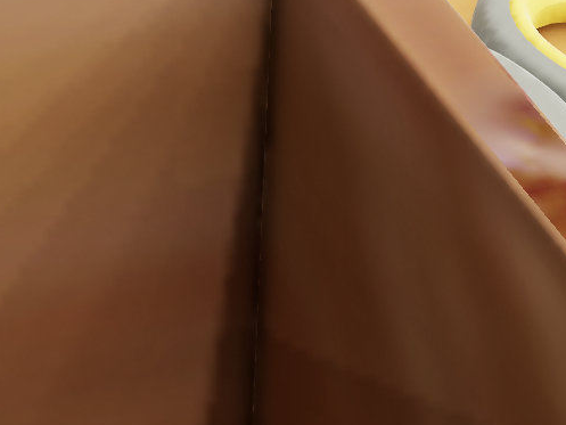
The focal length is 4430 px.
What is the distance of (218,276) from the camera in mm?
487

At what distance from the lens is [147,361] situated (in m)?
0.490

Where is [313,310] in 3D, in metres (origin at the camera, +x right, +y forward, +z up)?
(0.003, 0.477, -0.011)

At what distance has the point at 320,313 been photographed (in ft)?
1.558

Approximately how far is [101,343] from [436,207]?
0.060 m

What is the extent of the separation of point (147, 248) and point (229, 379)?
0.075 ft

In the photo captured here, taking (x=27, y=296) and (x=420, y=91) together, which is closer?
(x=420, y=91)

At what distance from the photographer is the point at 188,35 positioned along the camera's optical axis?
18.40 inches

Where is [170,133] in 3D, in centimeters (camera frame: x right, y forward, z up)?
(-1.2, 47.4, 0.8)

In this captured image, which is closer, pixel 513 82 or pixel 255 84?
pixel 513 82

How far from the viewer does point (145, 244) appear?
1.576 feet

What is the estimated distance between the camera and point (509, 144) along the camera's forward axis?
1.399ft

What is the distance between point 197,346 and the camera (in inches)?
19.35

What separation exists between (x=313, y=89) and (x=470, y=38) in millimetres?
27

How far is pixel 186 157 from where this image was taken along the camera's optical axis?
1.562 feet

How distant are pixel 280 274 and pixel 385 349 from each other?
2.8cm

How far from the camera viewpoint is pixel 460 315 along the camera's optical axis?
1.439ft

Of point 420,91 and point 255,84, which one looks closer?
point 420,91

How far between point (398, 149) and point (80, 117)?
0.040 metres

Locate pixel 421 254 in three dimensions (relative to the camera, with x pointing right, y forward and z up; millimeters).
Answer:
(14, 445, -4)
